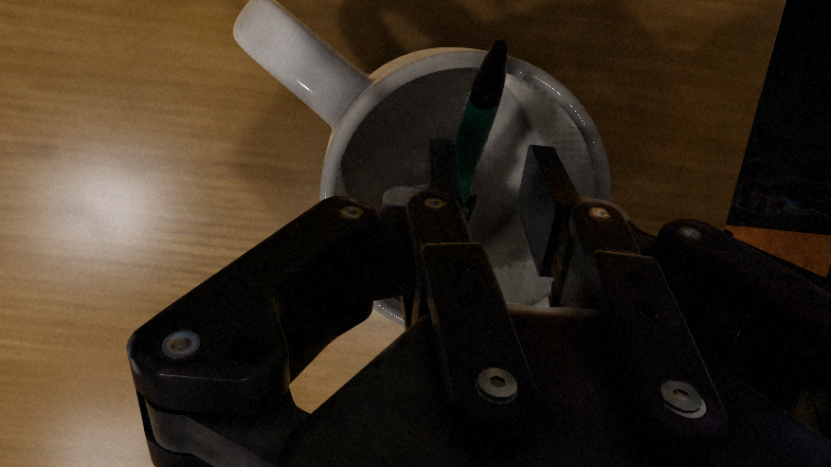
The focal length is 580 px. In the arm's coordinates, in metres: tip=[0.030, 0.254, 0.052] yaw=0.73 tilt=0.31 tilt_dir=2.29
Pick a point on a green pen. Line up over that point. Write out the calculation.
Green pen: at (476, 140)
Where the gripper would land: (473, 160)
Error right in the image ≈ -0.002 m
Error up in the image ≈ 0.007 m
Image right, in the arm's axes = (cos(yaw), sin(yaw)) = (cos(0.73), sin(0.73)) = (0.745, 0.667)
Image up, in the arm's axes = (-sin(yaw), cos(yaw)) = (-0.667, 0.745)
Move = error right * image right + error up * image up = -0.002 * (0.745, 0.667) + 0.007 * (-0.667, 0.745) = (-0.006, 0.004) m
Target = tip + move = (0.030, 0.254) + (-0.006, 0.004) = (0.024, 0.258) m
Distance to move = sqrt((-0.006)^2 + 0.004^2) = 0.007 m
Lined up already (within 0.02 m)? 0.007 < 0.02, so yes
